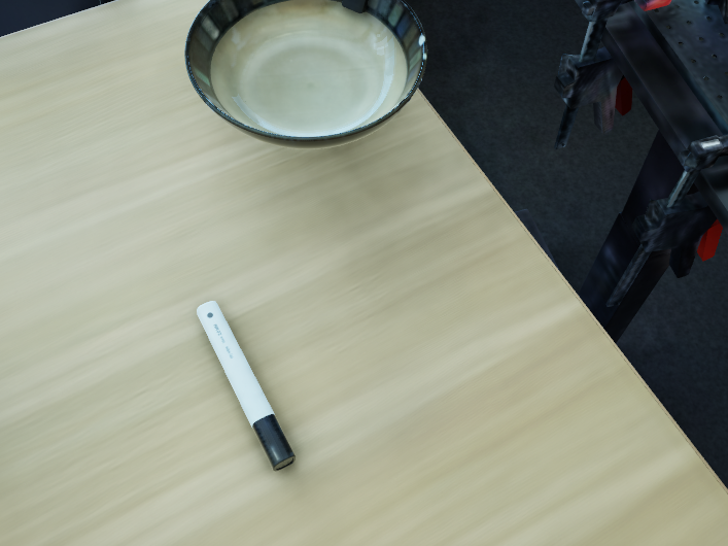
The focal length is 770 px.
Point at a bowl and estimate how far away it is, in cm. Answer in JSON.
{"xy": [273, 23], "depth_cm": 70.8}
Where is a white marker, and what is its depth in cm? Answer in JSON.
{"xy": [237, 373], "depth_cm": 57.3}
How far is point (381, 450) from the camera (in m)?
0.569
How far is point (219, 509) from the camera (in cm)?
54.1
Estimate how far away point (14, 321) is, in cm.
60.2
